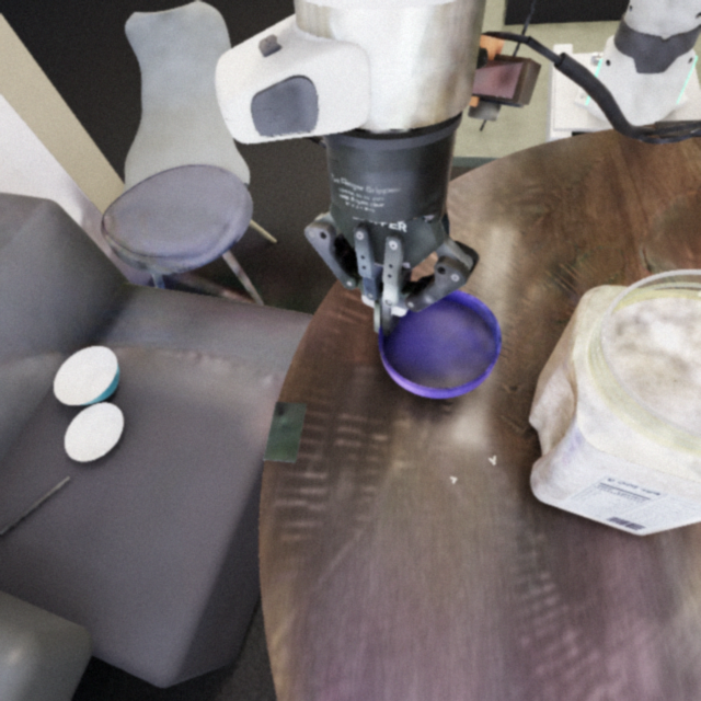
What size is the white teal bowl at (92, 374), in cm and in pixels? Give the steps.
Actual span: about 18.4 cm
Opposite edges: (53, 385), (118, 367)
Apparent span = sqrt((118 - 53)^2 + (385 - 367)^2) = 67 px
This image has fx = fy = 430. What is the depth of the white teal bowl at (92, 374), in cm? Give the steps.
Depth = focal length * actual span / apparent span = 430 * 18.4 / 67 = 118.1 cm
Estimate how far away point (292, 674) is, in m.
0.276
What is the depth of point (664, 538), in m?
0.283
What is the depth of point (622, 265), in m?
0.391
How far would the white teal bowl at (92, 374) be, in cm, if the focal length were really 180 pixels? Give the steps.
Depth = focal length * actual span / apparent span = 180 * 18.4 / 67 = 49.4 cm
